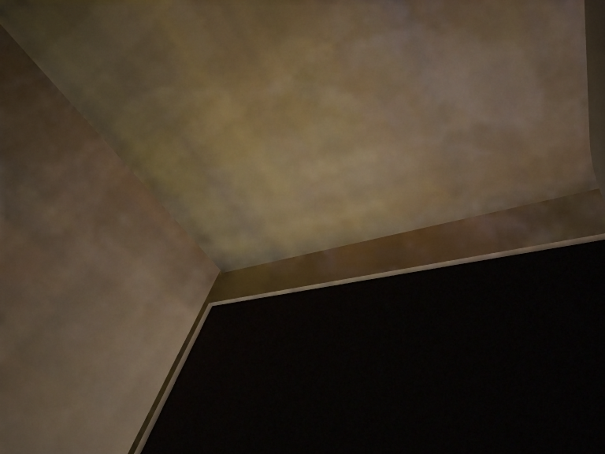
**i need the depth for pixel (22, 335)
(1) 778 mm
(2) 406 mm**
2

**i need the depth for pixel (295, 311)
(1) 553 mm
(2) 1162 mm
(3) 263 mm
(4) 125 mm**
1

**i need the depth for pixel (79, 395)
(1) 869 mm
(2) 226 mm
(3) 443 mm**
3

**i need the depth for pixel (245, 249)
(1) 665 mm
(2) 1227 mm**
1

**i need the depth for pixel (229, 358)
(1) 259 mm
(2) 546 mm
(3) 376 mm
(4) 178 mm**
2

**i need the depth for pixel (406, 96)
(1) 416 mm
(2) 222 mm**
1

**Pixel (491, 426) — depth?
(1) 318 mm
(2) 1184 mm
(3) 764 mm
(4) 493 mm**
1

